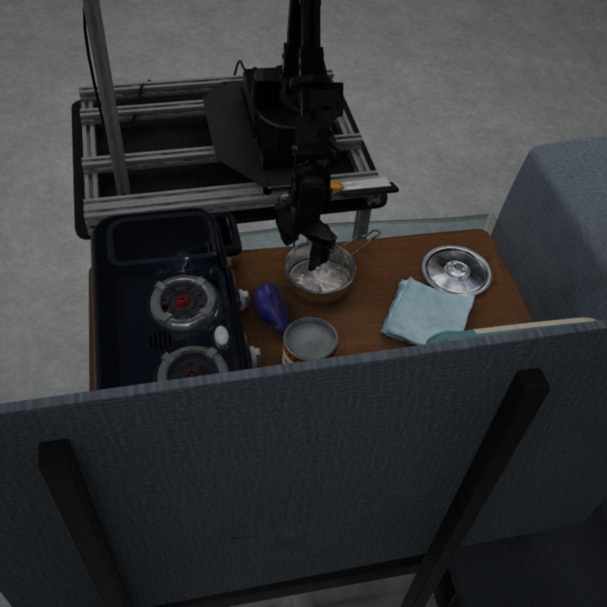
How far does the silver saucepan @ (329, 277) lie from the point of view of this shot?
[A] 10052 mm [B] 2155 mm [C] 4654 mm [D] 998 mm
D
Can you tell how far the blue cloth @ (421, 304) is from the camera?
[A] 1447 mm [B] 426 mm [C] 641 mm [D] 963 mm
D
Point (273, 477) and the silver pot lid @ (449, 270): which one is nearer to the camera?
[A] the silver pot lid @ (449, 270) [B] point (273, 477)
B
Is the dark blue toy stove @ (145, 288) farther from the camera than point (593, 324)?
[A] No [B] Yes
B
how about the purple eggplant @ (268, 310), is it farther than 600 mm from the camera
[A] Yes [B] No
A
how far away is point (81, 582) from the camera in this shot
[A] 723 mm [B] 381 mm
A
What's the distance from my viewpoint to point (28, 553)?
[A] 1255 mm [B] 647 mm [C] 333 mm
B
